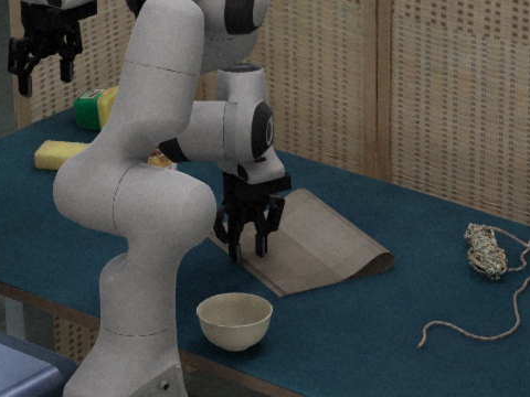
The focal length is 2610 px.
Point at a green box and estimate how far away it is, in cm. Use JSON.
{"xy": [85, 114], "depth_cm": 488.5}
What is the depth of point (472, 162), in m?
4.890
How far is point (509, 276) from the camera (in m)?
4.306
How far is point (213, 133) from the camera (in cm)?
412.8
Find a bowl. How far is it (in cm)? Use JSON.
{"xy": [231, 331], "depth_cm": 401.8}
